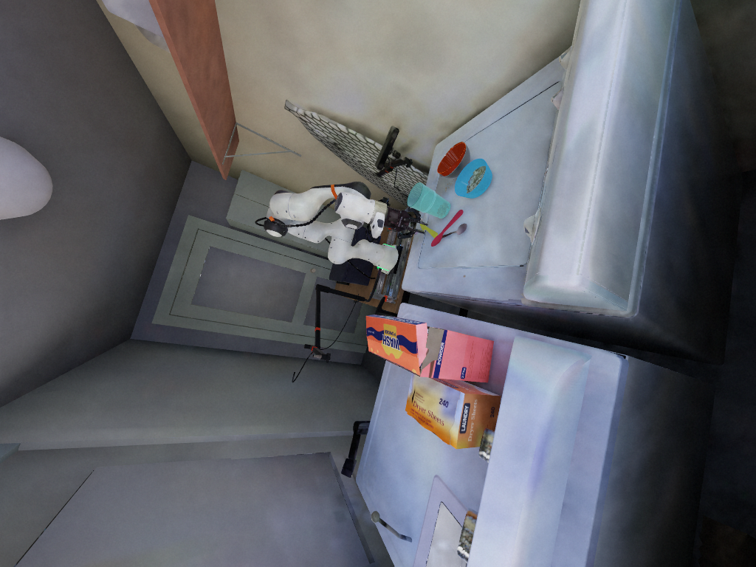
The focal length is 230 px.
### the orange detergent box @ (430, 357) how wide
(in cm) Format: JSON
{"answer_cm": 10}

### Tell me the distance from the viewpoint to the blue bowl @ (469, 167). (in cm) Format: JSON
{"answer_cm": 75}

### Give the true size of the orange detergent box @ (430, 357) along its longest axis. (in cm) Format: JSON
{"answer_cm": 31}

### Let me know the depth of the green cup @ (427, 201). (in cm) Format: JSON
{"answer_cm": 79}

